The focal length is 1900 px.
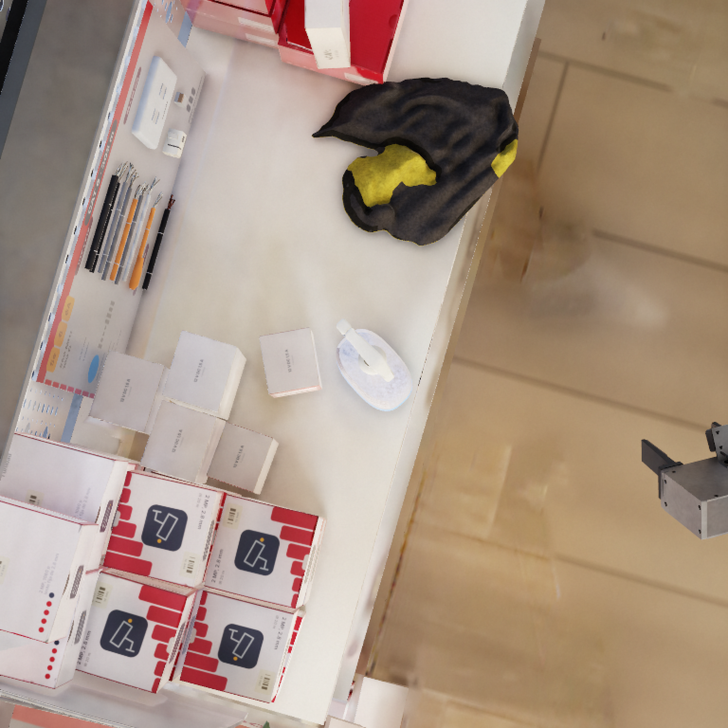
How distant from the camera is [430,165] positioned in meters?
2.187

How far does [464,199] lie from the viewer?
2.178 metres

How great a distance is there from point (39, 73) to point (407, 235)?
33.64 inches

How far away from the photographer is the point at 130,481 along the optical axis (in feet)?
6.258

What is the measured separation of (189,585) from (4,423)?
379 mm

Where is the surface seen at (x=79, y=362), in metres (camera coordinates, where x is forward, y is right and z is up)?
(2.026, -0.304, 0.002)

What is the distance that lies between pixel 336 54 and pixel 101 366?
1.416ft

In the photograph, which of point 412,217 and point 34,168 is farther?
point 412,217

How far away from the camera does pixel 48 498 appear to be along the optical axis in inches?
71.46

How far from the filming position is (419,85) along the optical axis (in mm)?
2188

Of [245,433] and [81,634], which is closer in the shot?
[81,634]

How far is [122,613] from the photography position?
6.224ft

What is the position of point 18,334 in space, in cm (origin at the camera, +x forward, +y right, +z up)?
(154.7, -28.1, 2.4)

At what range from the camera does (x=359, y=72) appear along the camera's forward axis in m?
2.141

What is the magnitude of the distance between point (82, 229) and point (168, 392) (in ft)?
0.762

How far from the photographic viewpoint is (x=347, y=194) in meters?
2.184

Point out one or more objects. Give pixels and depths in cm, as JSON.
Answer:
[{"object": "small white box", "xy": [292, 372], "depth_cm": 208.7}]

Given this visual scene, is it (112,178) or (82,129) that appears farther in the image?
(112,178)
